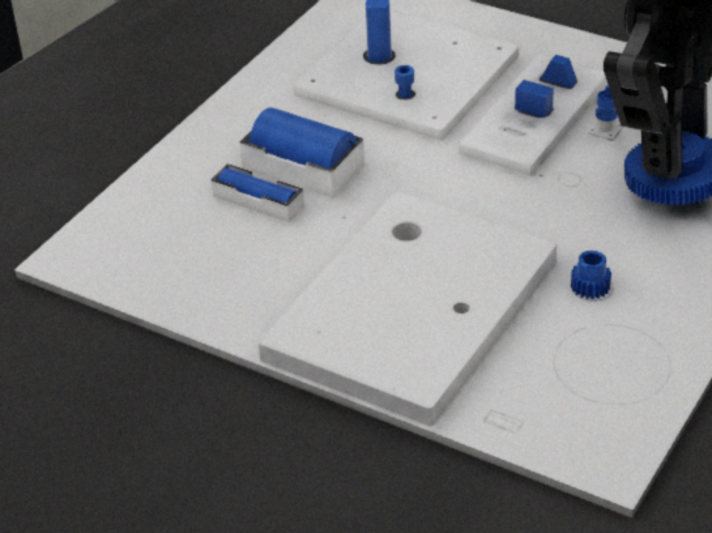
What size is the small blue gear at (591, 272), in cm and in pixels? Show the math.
True size ≈ 2.6 cm
Opposite edges: (591, 250), (591, 297)
Size in the image = 297 - 250 = 47 px
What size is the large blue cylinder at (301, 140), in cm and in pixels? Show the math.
True size ≈ 5.9 cm
Opposite edges: (253, 125), (344, 154)
Size in the image = sqrt((344 - 253)^2 + (154 - 125)^2) = 96 px
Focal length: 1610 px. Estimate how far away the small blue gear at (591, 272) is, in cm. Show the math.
Distance from the camera = focal length * true size / size in the image = 1610 * 2.6 / 47 = 89.1 cm
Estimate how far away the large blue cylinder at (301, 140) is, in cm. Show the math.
Distance from the camera = focal length * true size / size in the image = 1610 * 5.9 / 96 = 98.9 cm
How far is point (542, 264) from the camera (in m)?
0.90
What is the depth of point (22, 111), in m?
1.06
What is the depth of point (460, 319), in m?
0.86
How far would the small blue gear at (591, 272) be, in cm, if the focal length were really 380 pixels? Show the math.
Distance from the camera = focal length * true size / size in the image = 380 * 2.6 / 47 = 21.0 cm
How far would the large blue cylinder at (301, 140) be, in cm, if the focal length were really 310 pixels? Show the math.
Distance from the camera = focal length * true size / size in the image = 310 * 5.9 / 96 = 19.1 cm
